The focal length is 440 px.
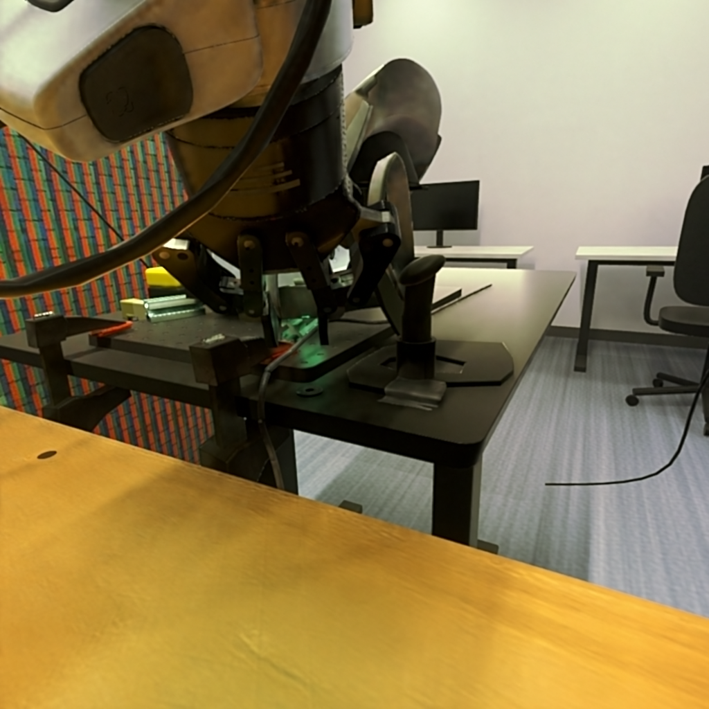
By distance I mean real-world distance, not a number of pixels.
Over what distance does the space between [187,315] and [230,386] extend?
0.875 feet

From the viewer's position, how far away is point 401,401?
0.32 metres

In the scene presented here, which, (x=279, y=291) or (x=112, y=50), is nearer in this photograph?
(x=112, y=50)

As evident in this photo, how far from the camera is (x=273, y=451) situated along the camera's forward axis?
336 mm

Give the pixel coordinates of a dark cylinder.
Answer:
(404, 275)

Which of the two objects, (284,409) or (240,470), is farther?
(240,470)

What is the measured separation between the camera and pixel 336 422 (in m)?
0.30

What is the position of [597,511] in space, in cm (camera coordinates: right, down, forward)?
(82.4, 53.1, 149.6)

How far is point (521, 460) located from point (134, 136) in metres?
1.92

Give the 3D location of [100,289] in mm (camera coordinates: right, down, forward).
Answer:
(-683, -174, 1186)

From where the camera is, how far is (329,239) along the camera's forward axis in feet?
0.77

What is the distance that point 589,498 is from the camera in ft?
5.13

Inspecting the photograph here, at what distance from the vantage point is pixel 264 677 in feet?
0.37

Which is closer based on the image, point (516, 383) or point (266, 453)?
point (516, 383)

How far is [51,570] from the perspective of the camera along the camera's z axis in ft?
0.49

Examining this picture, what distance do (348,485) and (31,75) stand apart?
66.03 inches

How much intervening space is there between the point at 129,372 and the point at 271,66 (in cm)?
34.0

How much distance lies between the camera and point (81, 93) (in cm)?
11.3
